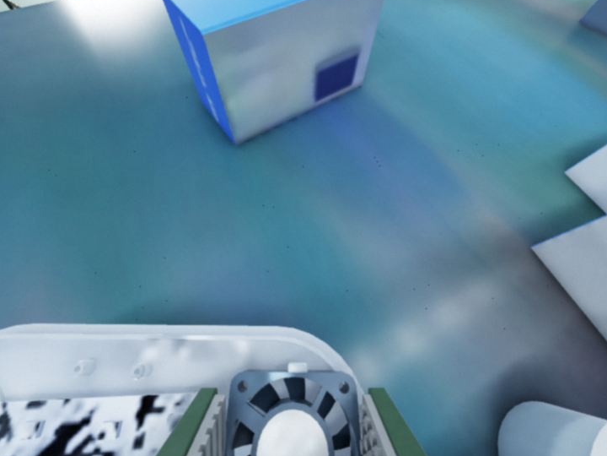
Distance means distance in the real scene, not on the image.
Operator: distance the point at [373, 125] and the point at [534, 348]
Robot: Around 237 mm.
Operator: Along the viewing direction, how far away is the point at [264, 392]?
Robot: Around 77 mm.
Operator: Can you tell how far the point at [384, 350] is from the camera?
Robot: Around 171 mm.
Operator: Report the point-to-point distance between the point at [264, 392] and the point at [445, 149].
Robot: Around 277 mm.
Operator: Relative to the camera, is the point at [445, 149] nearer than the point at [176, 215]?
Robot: No.
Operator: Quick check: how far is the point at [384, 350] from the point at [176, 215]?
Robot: Around 201 mm.
